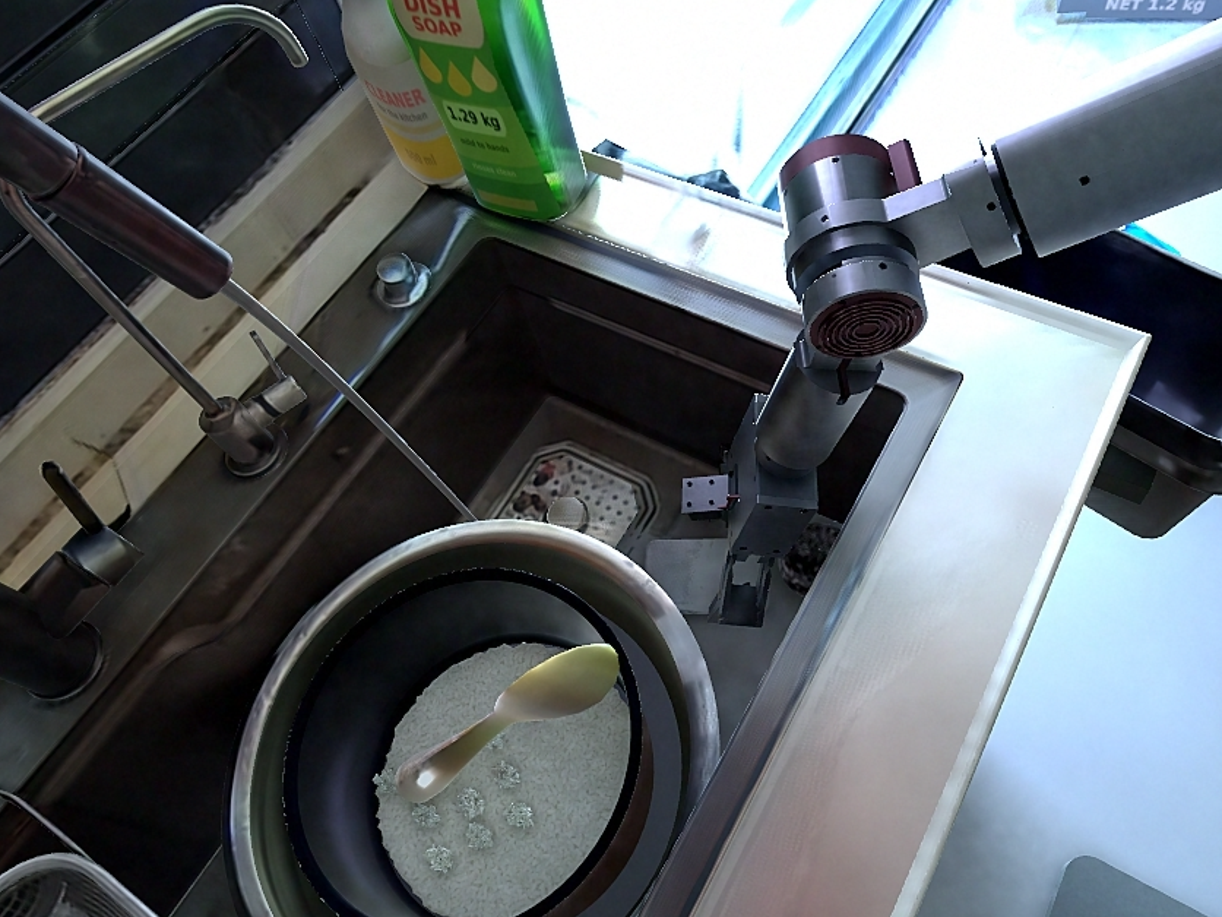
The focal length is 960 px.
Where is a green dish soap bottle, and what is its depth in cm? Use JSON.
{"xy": [464, 25], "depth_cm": 59.3}
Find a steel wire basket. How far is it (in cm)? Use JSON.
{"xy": [32, 910], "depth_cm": 55.1}
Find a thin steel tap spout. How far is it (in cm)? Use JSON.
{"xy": [146, 53], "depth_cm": 47.7}
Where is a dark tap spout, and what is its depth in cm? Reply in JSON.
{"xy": [151, 237], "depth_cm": 43.1}
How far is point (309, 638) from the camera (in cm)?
72.0
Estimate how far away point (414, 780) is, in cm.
67.9
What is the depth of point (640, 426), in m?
0.87
